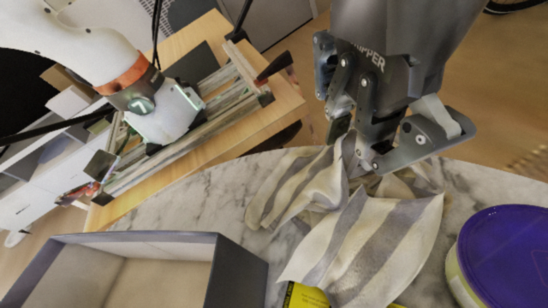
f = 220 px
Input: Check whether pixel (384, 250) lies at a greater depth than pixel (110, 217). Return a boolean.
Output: false
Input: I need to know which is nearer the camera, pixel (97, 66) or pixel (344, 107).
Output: pixel (344, 107)
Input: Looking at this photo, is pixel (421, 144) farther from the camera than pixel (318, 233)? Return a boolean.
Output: false
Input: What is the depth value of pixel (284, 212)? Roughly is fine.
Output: approx. 25cm
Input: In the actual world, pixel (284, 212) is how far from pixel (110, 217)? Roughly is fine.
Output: approx. 48cm
